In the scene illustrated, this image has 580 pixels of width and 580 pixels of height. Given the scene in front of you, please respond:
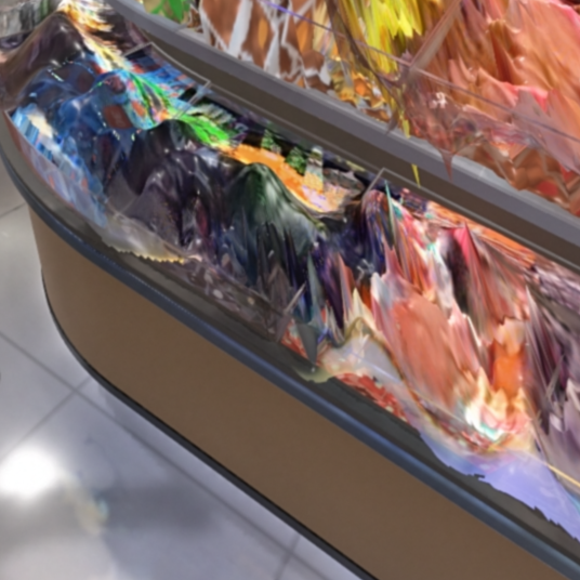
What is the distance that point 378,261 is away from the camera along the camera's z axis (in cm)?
59.2

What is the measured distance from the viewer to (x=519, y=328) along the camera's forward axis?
1.860ft

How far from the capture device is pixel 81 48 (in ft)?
2.36

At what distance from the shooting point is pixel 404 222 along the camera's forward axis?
0.59 m

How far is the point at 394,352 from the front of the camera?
1.833ft

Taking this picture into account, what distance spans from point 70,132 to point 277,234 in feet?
1.10

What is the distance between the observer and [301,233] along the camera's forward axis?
23.68 inches

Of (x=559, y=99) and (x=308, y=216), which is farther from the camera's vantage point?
(x=308, y=216)

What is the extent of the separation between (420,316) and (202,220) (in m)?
0.31

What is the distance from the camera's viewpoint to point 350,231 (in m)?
0.62

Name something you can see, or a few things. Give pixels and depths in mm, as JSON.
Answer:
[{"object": "tier bin", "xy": [227, 28], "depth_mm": 550}]

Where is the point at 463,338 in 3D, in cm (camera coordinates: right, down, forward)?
(21.2, 5.8, 58.1)

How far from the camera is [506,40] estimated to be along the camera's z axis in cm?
50.8

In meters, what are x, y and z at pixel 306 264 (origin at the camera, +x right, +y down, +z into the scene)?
(0.021, -0.034, 0.597)

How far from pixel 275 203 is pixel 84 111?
0.32 m

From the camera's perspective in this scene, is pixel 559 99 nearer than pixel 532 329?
Yes

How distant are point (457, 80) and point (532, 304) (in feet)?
0.90

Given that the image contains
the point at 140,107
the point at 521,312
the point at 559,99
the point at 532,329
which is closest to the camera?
the point at 559,99
